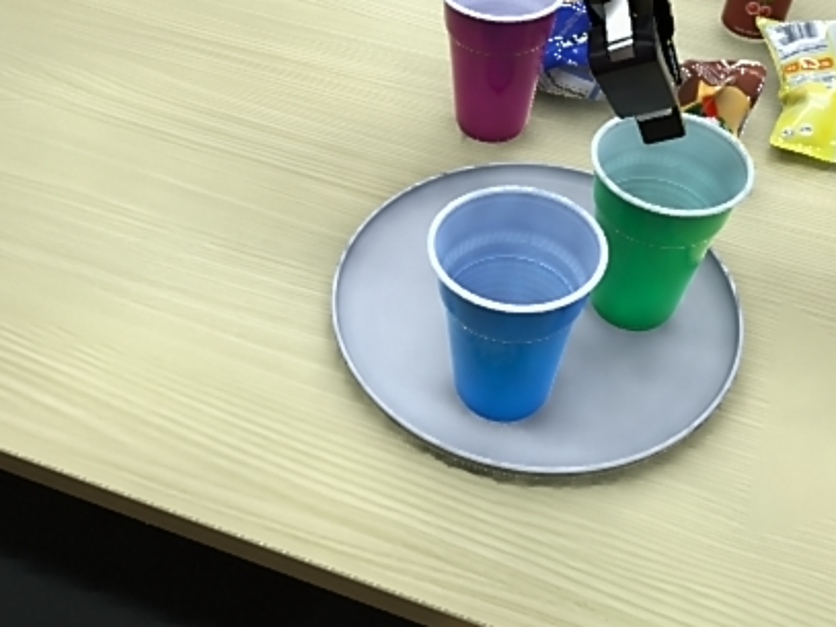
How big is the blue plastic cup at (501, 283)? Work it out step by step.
Physical size ≈ 12.6 cm
Endpoints: (455, 388), (544, 190)
Size in the image = √((544 − 455)² + (388 − 190)²) = 217 px
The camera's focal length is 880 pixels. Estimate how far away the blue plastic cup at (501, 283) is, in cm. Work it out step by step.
Depth = focal length × physical size / size in the image = 880 × 12.6 / 217 = 51.1 cm
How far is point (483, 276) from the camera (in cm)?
51.3
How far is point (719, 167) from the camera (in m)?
0.526
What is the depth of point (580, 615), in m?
0.452
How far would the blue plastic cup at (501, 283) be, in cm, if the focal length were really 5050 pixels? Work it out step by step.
Depth = focal length × physical size / size in the image = 5050 × 12.6 / 217 = 293.2 cm
